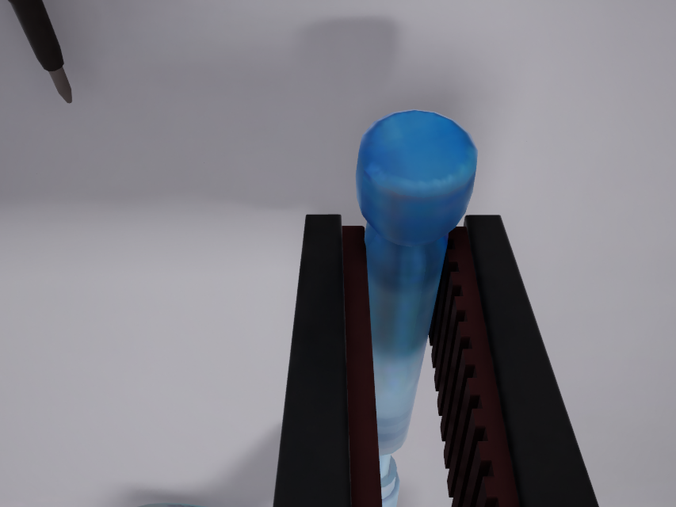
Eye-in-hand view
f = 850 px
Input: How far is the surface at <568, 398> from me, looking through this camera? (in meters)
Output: 0.202 m.
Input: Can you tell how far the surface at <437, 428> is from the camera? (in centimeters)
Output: 21.3 cm.
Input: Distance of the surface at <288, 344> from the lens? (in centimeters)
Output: 18.0 cm.
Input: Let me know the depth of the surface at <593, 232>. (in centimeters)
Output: 15.1 cm.
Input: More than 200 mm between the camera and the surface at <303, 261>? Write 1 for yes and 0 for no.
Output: 0
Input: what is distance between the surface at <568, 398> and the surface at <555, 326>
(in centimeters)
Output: 3.3 cm.
